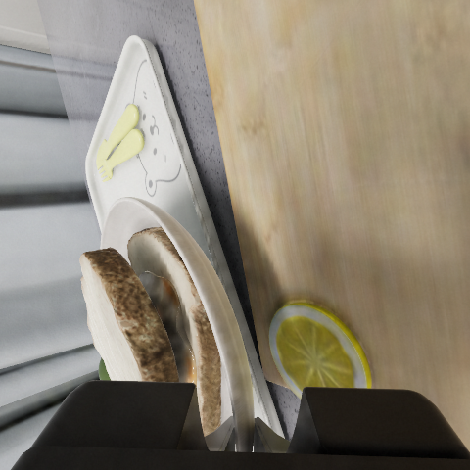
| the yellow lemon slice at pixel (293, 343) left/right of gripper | right |
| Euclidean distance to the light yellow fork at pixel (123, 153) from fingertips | 27 centimeters |
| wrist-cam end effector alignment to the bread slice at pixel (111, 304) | 7 centimeters to the left; 6 centimeters up |
